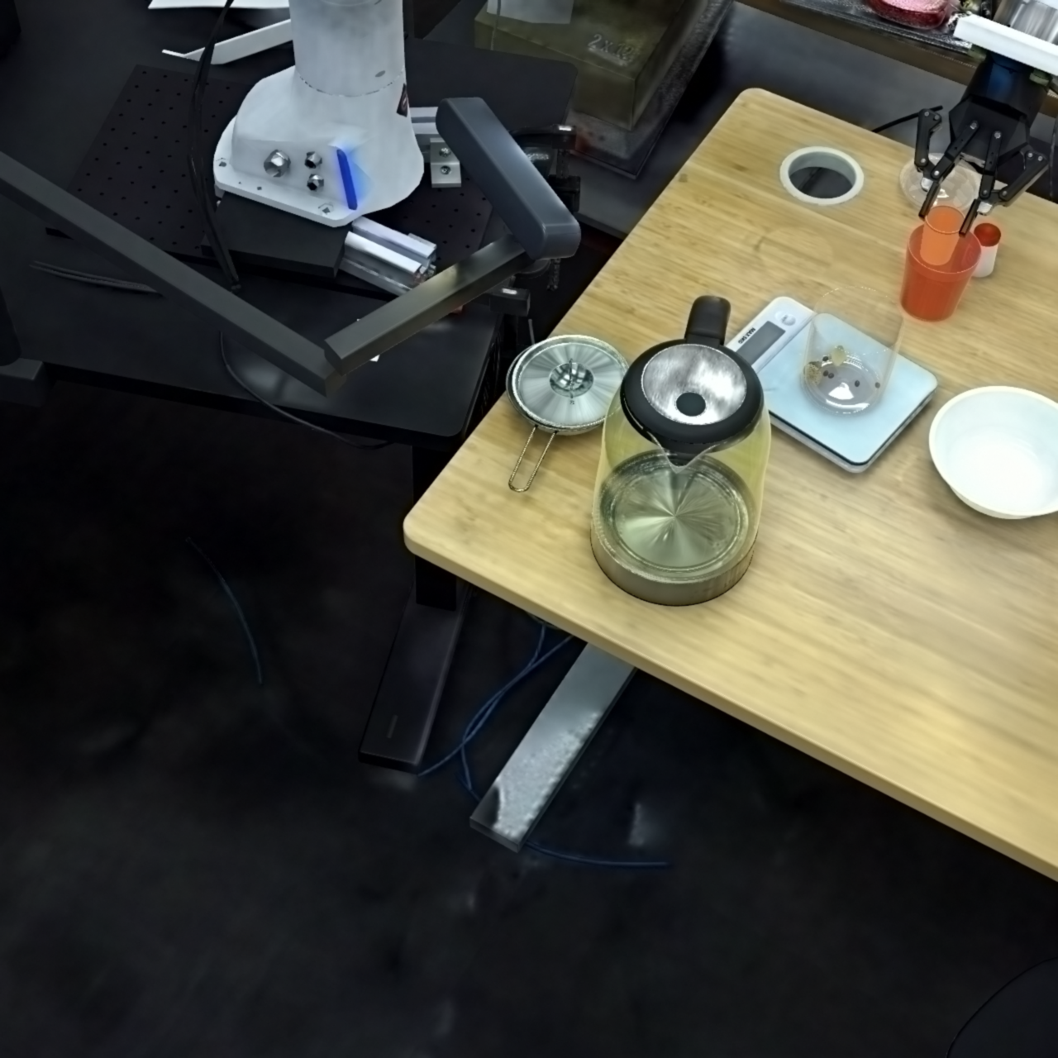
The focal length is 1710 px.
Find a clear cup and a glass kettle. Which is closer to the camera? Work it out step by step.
Clear cup: pixel (868, 371), depth: about 163.5 cm
Glass kettle: pixel (658, 498), depth: about 147.6 cm
Compare the depths: 147.6 < 163.5
Closer: glass kettle
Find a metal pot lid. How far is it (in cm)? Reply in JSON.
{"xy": [590, 371], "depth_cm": 171.9}
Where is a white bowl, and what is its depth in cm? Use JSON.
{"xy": [1001, 468], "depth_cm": 169.2}
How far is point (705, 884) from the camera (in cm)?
223.5
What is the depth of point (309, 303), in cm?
180.6
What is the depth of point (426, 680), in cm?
237.0
